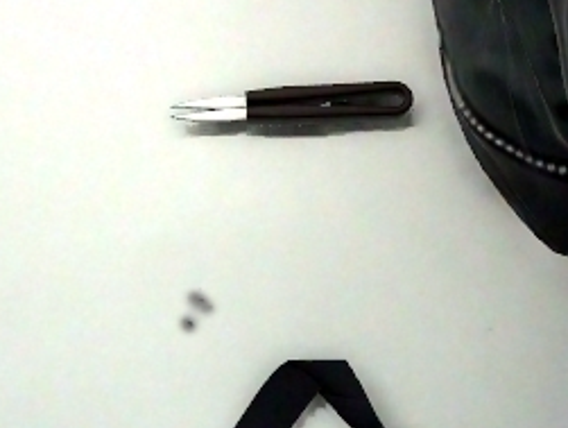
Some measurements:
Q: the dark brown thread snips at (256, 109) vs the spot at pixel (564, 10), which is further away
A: the dark brown thread snips at (256, 109)
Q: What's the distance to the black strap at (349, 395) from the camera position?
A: 43.7 centimeters
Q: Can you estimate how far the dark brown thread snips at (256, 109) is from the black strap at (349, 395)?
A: 13.0 centimeters
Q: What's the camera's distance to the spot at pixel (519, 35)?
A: 41.7 centimeters
